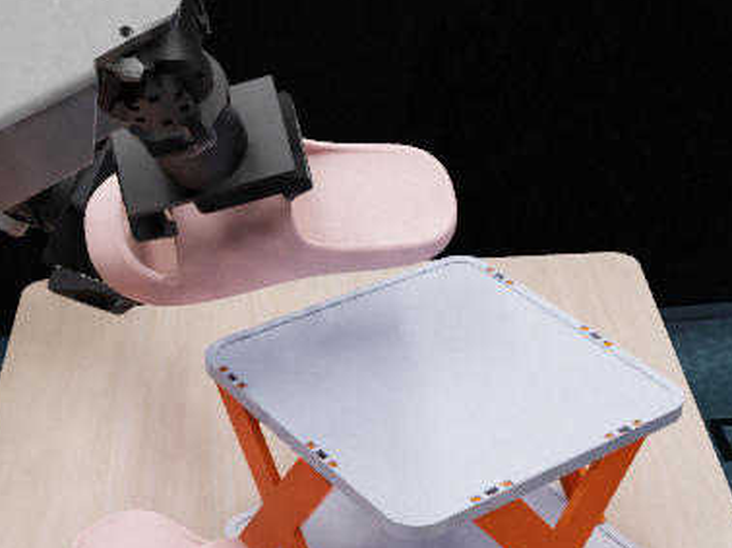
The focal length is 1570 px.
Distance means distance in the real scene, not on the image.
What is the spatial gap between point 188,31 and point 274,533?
41.0 centimetres

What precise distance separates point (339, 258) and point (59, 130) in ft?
0.99

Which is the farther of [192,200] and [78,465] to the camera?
[78,465]

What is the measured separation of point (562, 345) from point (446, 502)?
198 millimetres

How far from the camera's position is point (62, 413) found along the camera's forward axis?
1357mm

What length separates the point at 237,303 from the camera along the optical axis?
1.51 m

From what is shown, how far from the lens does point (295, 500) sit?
1.05m

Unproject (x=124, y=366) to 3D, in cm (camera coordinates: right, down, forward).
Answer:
(-21.4, 8.3, 141.7)

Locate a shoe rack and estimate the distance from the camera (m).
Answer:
(448, 485), 0.970 m

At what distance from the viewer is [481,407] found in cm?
104.3

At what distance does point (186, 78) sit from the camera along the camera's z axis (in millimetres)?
826

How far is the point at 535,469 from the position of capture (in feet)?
3.21

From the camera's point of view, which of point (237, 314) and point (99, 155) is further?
point (237, 314)

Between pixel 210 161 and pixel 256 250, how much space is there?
112 millimetres

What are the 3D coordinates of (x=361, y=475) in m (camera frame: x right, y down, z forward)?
(-0.003, 0.126, 0.982)

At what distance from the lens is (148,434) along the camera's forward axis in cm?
132.5

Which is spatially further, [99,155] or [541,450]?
[99,155]

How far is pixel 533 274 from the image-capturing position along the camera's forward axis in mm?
1540
